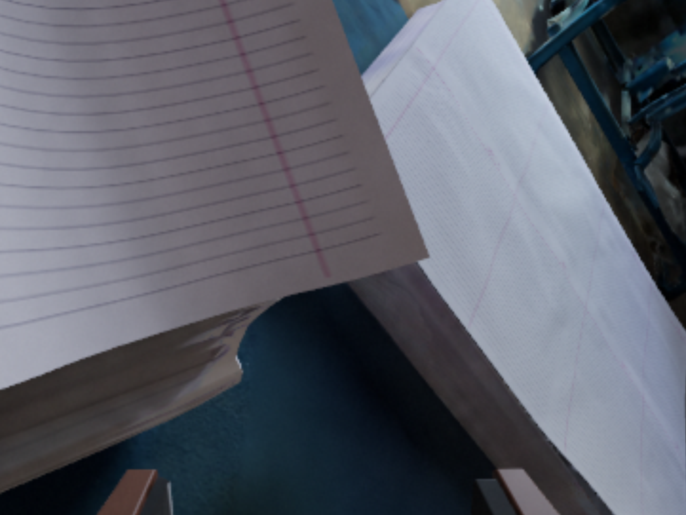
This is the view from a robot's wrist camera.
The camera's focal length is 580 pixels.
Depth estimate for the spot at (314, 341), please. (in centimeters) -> 58.6 cm
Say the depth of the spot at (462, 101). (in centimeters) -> 78.9 cm
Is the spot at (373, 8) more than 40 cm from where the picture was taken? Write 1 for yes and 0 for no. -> 1
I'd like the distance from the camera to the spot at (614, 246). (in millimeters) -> 1076 mm
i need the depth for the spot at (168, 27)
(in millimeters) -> 268 mm
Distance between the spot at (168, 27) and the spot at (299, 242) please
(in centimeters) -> 11.3 cm
